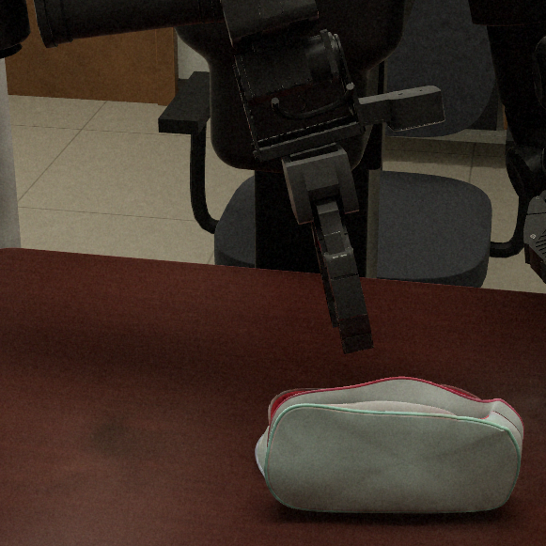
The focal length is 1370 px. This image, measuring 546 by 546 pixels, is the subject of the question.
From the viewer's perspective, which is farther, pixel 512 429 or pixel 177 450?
pixel 177 450

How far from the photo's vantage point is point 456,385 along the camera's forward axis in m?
1.46

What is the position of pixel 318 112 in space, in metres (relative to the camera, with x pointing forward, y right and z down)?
(1.213, 0.040, -0.143)

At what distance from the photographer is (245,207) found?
8.226 feet

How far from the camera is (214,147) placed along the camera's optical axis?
5.197ft

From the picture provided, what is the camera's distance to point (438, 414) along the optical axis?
117.6 centimetres

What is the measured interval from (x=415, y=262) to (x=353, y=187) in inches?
44.67

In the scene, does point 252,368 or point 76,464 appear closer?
point 76,464

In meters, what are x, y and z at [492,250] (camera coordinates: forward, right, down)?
(2.455, 0.390, -0.041)

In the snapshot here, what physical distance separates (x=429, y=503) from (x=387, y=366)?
11.12 inches

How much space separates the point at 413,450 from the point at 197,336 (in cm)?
41.7

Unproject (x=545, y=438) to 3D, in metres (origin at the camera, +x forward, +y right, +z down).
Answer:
(1.372, 0.267, 0.162)

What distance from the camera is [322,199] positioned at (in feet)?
3.92

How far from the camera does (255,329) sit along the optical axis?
1.56 metres

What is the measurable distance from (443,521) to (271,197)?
2.088 ft

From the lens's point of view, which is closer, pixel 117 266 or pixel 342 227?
pixel 342 227

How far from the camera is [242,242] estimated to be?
2.37 m

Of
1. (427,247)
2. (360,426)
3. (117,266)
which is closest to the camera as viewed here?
(360,426)

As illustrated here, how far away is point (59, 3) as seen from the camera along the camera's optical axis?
3.827ft

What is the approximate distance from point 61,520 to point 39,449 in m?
0.12

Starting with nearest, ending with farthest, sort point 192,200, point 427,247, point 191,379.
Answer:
1. point 191,379
2. point 427,247
3. point 192,200

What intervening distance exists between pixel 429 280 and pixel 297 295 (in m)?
0.66

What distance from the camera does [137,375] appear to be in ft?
4.83
